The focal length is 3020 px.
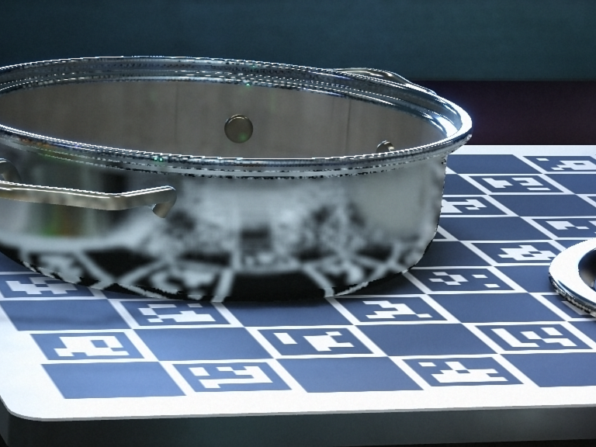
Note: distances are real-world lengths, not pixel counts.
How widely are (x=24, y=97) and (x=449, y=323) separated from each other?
109 mm

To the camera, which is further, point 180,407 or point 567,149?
point 567,149

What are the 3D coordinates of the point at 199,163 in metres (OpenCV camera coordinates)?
(-0.017, -0.010, 0.523)

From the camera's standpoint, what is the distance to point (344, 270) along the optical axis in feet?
1.778

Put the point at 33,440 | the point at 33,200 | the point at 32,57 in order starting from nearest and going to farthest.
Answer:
the point at 33,440
the point at 33,200
the point at 32,57

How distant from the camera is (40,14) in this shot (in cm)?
68.1

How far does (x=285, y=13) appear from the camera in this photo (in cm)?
69.7

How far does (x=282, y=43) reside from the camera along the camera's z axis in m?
0.700

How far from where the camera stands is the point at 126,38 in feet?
2.261

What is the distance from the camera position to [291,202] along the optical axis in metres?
0.532

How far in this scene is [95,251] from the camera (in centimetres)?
53.6

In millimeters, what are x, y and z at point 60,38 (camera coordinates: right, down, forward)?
(-54, -42, 685)

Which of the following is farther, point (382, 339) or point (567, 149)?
point (567, 149)

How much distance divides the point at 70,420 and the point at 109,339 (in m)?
0.046

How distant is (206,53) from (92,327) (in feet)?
0.610

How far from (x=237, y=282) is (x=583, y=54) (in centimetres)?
21.0

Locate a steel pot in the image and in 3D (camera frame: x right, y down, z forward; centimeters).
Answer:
[222, 183], at (-1.3, -0.7, 52.8)

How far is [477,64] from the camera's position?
71.6cm
